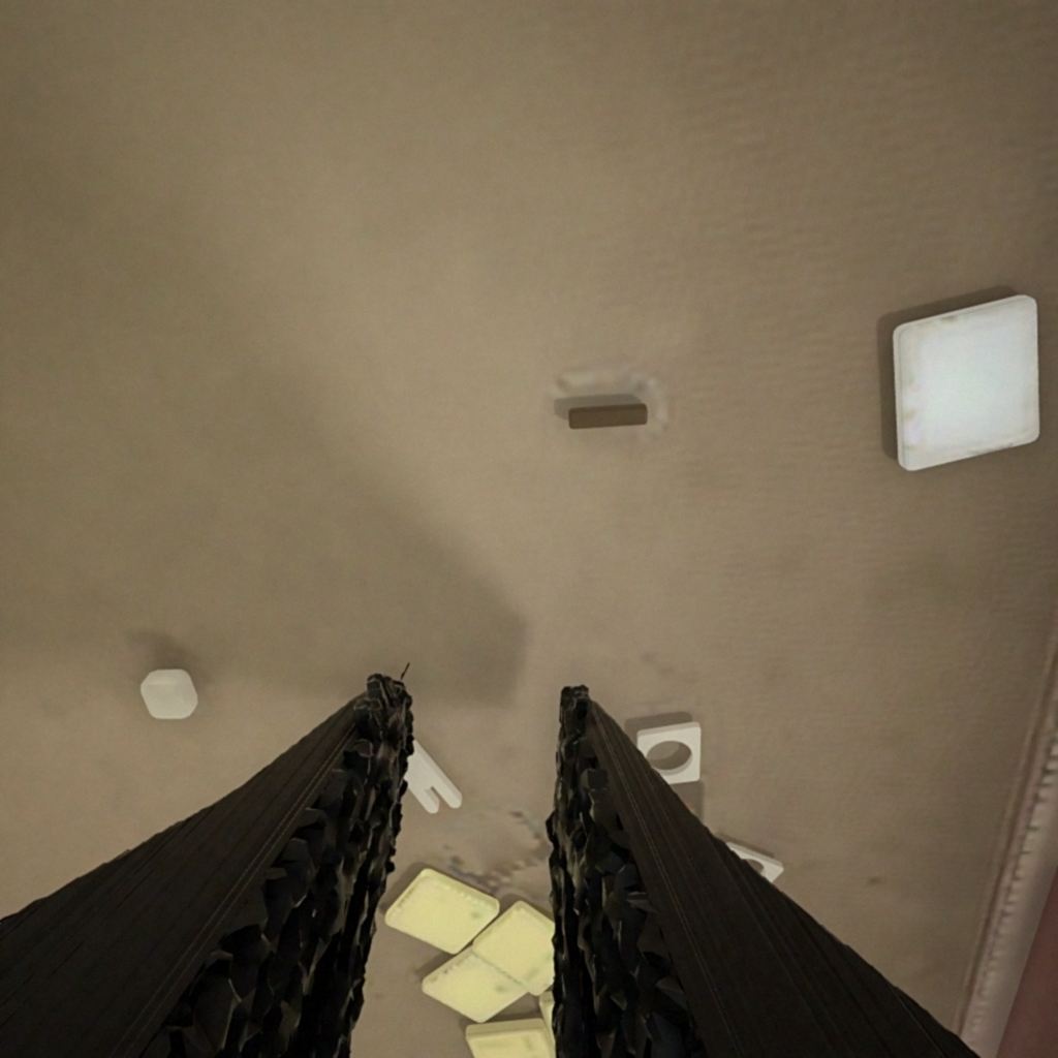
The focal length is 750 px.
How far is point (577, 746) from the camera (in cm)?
7.9
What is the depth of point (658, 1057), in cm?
3.9
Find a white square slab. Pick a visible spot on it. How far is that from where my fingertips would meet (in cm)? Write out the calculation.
Where the fingertips would meet: at (482, 728), depth: about 9.7 cm
White square slab: at (941, 358), depth: about 8.1 cm
Ahead = object depth - fingertip depth = 8.1 - 9.7 = -1.6 cm
Right of the fingertips: about 5.1 cm
Down from the fingertips: about -4.4 cm
Total distance = sqrt(ahead^2 + right^2 + down^2) = sqrt((-1.6)^2 + 5.1^2 + (-4.4)^2) = 6.9 cm
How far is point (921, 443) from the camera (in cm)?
8.6
